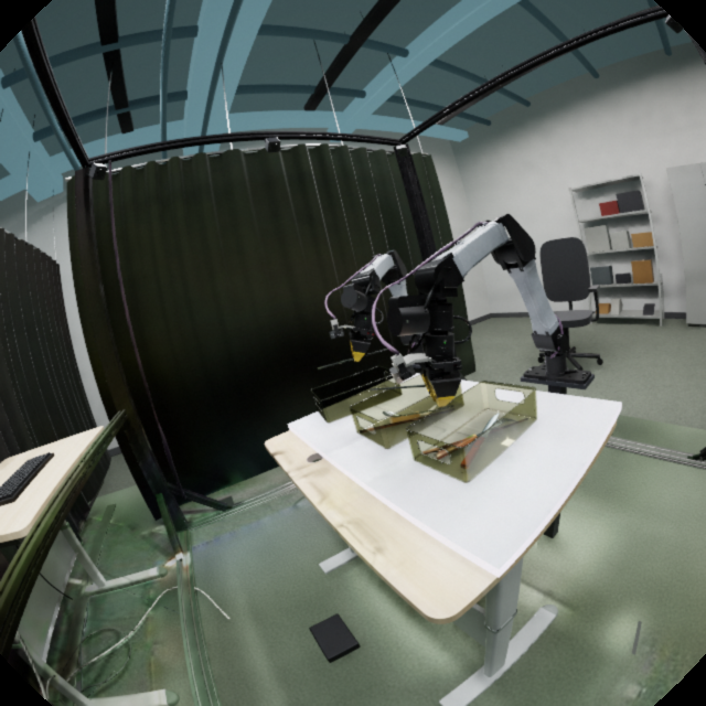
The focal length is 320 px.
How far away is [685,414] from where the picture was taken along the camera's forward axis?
3.549 feet

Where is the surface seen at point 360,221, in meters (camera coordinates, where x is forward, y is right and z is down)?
(2.111, 0.050, -0.924)

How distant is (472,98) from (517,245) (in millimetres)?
1423

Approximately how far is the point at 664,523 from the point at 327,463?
1.257 meters

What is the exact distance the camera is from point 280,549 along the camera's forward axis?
119.0 centimetres

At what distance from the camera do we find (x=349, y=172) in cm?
204.1

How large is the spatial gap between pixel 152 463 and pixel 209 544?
1.582 ft

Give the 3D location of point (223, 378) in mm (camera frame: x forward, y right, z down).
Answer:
(1770, -762, 152)

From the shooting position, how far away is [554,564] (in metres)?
0.759

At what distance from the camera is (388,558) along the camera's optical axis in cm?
40.2

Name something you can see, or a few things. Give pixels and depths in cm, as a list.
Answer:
- smoky clear plastic bin (463, 421): 69.1 cm

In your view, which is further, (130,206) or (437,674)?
(130,206)

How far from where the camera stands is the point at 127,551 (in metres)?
1.202

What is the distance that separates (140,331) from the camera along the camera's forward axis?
59.15 inches

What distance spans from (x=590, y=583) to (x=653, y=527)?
35.3 centimetres

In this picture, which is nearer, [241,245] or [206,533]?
[206,533]

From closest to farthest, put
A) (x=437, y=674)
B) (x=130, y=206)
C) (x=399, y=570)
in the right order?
(x=399, y=570) → (x=437, y=674) → (x=130, y=206)

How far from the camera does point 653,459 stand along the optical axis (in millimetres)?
952
